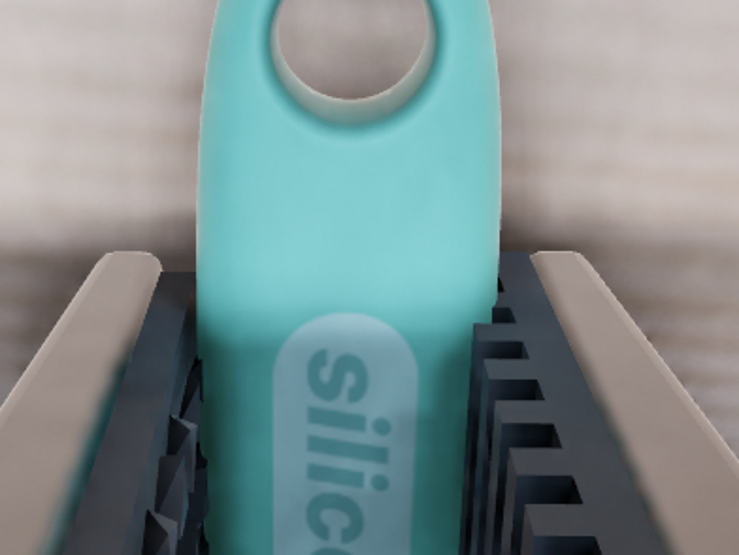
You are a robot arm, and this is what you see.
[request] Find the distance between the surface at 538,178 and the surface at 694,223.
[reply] 1.1 cm
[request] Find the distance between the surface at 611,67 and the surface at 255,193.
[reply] 3.0 cm
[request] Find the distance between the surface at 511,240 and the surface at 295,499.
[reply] 2.7 cm
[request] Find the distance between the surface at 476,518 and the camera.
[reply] 5.5 cm
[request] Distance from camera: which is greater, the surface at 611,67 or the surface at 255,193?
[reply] the surface at 611,67
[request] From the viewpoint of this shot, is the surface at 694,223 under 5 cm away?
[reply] no
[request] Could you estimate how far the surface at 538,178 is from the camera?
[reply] 7.8 cm
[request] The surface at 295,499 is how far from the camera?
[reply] 6.0 cm
